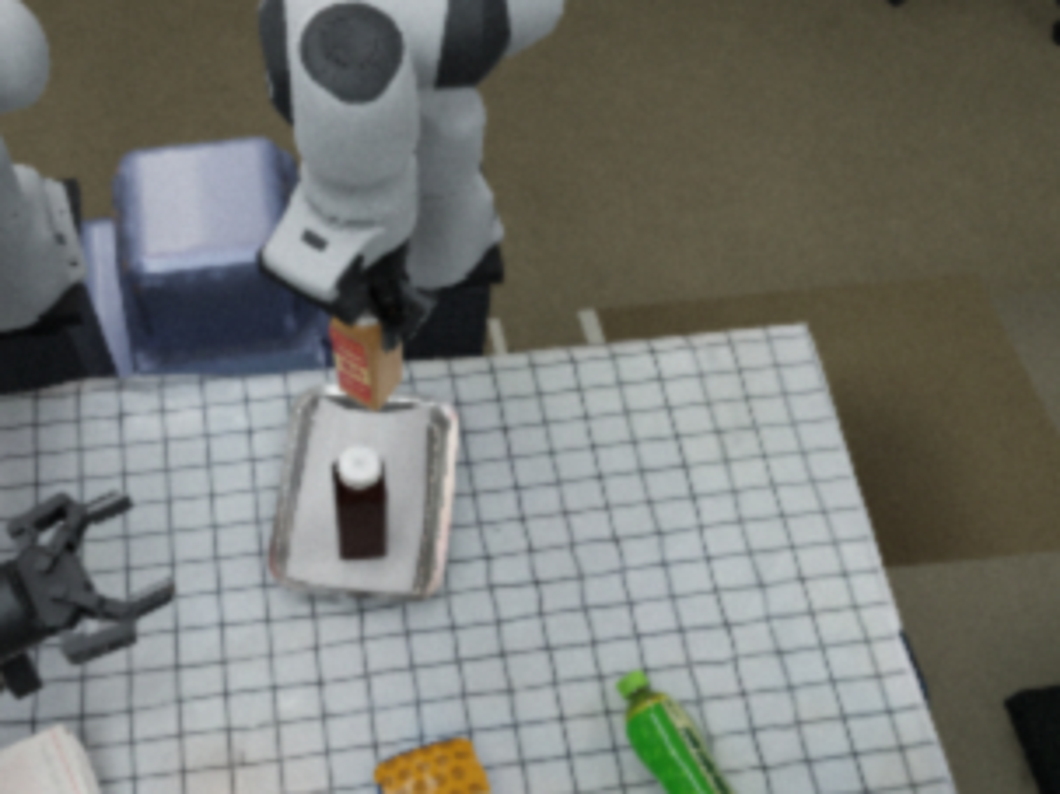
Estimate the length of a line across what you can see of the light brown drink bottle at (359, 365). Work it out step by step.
True span ~ 6.4 cm
Edges: (335, 365), (402, 365)
Span in the image = 402 - 335 = 67 px
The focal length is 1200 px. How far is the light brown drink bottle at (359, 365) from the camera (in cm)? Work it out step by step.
Distance = focal length * true span / span in the image = 1200 * 6.4 / 67 = 114.6 cm
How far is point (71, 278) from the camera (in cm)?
140.5
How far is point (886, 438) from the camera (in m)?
2.206
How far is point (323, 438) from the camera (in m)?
1.324
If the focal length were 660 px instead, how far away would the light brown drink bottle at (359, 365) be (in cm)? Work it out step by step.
Distance = focal length * true span / span in the image = 660 * 6.4 / 67 = 63.0 cm
